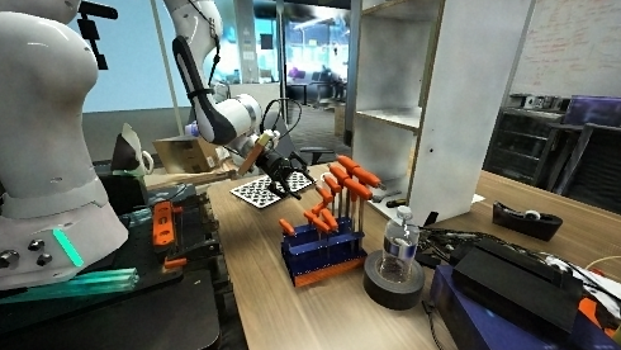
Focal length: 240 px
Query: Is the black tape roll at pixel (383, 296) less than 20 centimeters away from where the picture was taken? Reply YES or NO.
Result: NO
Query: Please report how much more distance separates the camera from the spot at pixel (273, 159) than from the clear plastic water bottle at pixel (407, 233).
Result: 24.9 centimeters
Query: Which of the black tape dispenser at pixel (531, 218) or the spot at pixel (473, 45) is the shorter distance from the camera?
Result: The spot at pixel (473, 45)
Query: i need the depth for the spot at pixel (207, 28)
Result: 56.4 centimeters
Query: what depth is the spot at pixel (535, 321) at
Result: 35.7 centimeters
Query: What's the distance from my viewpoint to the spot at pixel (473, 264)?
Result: 44.6 centimeters
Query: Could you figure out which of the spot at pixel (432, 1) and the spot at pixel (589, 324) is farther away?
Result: The spot at pixel (432, 1)
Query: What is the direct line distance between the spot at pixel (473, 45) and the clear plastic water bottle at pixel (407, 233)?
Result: 47.7 centimeters
